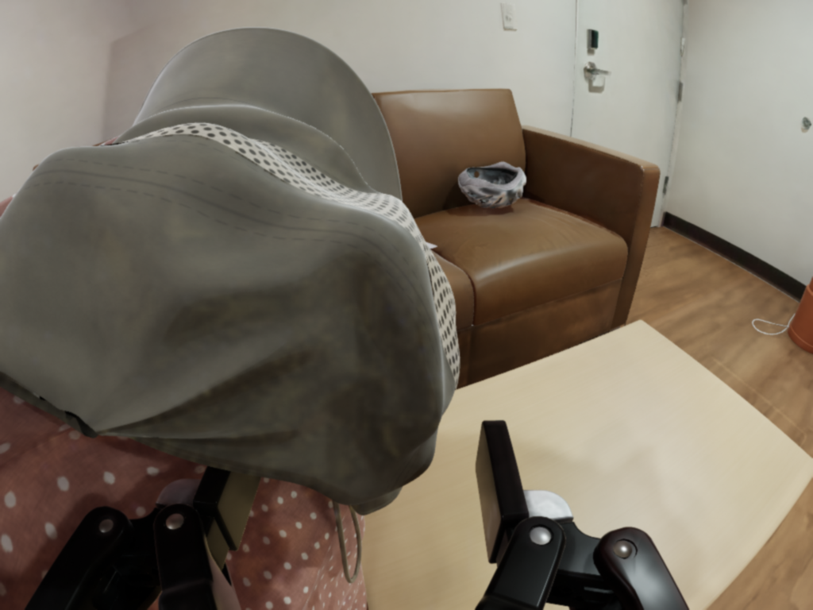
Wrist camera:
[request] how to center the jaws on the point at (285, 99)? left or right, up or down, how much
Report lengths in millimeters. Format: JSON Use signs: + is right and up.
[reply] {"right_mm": -31, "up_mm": 101}
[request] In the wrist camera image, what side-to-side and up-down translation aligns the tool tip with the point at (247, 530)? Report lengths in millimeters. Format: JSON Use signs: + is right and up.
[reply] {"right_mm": -71, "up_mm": -95}
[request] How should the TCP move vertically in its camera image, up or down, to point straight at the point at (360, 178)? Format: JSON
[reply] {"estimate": "up"}
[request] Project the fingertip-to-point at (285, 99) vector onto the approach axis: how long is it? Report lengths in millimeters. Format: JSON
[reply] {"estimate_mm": 52}
